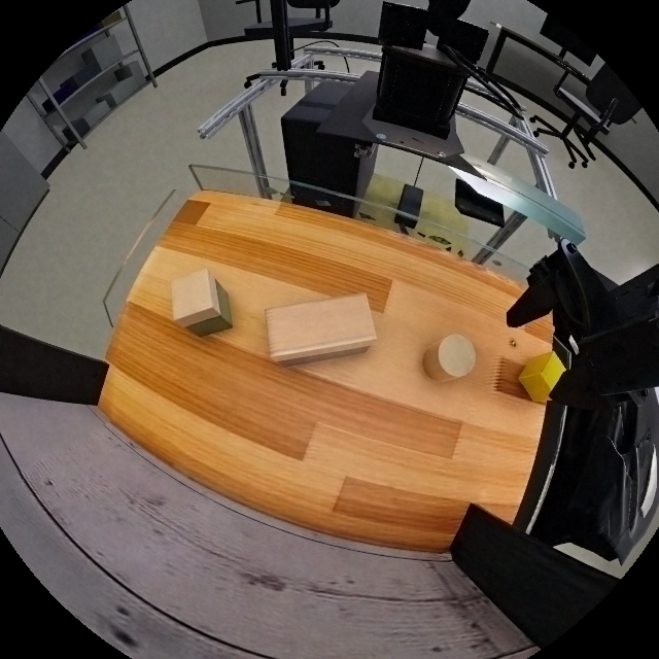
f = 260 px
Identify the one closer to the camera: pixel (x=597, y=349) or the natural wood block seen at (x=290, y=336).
Pixel (x=597, y=349) is closer to the camera.

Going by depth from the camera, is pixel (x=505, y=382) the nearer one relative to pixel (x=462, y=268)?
yes

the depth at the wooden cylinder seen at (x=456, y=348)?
The depth is 15.8 centimetres.

